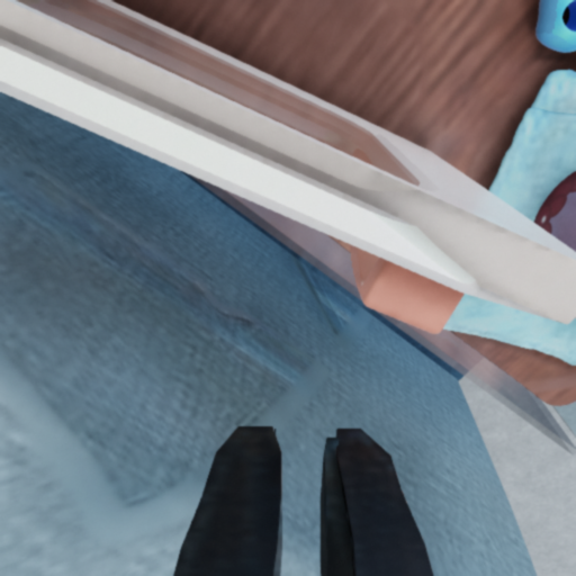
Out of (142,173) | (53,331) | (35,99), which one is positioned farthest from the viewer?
(142,173)

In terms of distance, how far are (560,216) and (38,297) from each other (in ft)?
0.696

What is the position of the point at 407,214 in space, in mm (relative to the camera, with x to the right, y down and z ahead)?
(21, -13, 96)

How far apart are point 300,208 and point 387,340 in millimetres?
406

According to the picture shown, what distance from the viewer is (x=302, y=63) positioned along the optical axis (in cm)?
21.0

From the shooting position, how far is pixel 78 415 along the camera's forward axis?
8.28 inches

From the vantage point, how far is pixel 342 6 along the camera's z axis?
0.202 metres

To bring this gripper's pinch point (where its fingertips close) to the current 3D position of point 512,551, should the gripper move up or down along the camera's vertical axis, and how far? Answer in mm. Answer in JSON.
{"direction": "down", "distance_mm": 128}

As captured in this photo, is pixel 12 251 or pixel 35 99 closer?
pixel 35 99

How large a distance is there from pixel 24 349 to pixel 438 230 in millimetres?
177

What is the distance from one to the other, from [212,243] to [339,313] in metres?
0.126

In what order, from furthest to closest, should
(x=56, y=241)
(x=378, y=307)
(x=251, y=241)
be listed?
(x=251, y=241) > (x=56, y=241) > (x=378, y=307)

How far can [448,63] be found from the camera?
0.688 ft

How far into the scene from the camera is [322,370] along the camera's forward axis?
0.355 meters

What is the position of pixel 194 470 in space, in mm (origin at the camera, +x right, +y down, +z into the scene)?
(-38, 75, 227)

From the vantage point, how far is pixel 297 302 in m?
0.412

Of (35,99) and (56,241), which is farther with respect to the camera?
(56,241)

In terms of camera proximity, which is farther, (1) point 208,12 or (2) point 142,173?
(2) point 142,173

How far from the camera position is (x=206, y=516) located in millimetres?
97

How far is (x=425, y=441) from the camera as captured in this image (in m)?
0.378

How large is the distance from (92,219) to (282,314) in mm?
138

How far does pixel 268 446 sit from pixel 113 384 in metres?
0.139

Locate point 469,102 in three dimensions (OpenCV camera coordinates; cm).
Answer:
(7.0, -7.2, 21.5)

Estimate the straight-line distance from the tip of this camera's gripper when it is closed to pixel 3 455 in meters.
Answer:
0.129

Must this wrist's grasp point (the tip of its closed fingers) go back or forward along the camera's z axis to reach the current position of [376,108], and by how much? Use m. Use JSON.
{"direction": "forward", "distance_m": 0.095}

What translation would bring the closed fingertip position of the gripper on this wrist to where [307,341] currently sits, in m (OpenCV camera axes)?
(0.010, 0.000, 0.251)

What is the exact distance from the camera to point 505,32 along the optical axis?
0.674ft
